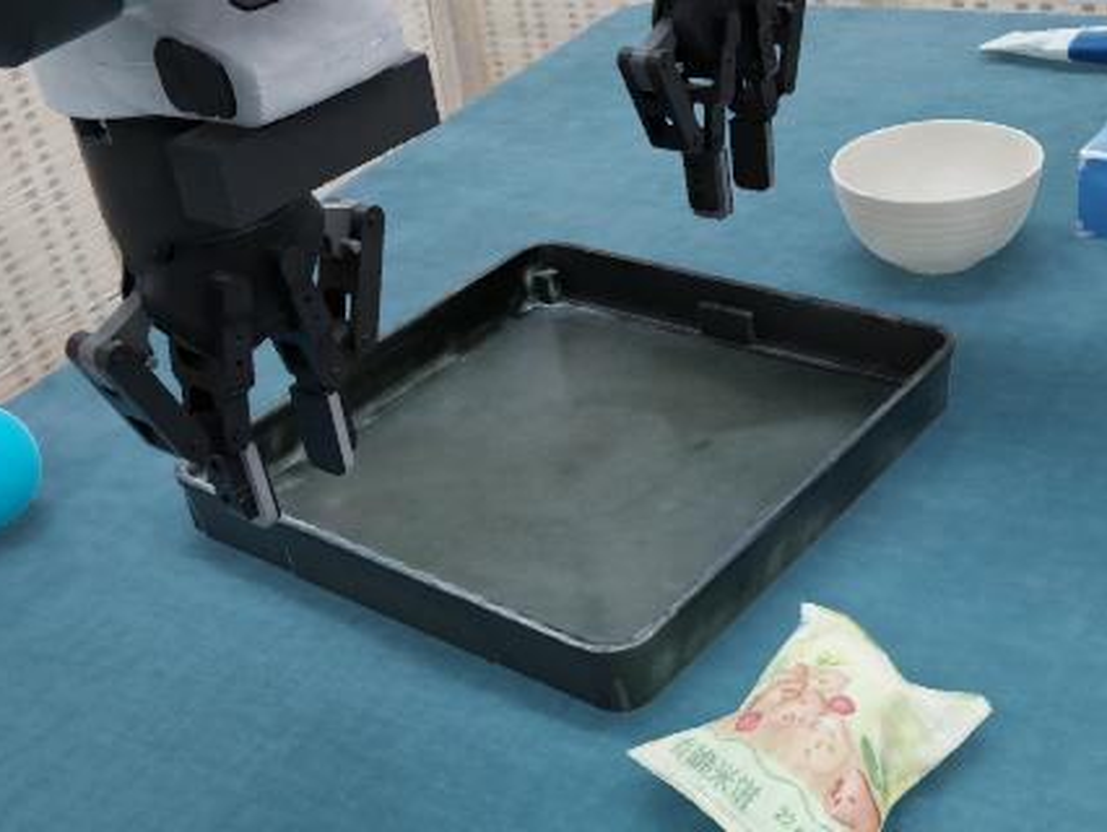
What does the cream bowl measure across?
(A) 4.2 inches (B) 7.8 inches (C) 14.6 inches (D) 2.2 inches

A

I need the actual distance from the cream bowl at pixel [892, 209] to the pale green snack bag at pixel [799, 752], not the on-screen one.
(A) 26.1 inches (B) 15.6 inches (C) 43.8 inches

B

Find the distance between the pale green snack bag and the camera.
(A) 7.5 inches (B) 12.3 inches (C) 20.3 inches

C

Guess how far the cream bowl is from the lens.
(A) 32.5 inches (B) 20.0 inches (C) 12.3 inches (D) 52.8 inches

A

